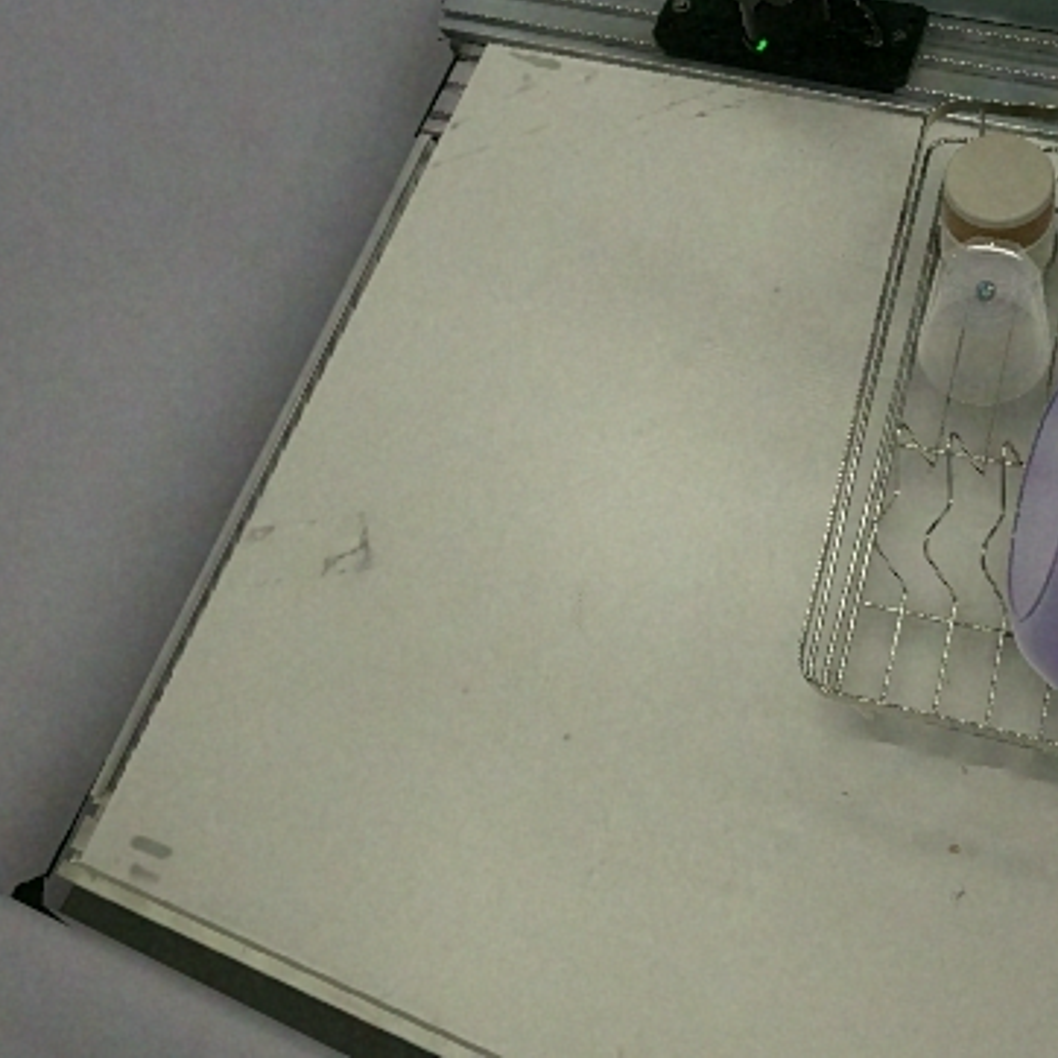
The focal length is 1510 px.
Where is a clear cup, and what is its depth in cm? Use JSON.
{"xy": [983, 314], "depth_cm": 88.3}
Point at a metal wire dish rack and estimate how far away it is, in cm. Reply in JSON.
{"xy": [948, 106], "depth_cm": 96.6}
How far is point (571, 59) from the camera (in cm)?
119.9
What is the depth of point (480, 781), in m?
0.936
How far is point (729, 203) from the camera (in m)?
1.099
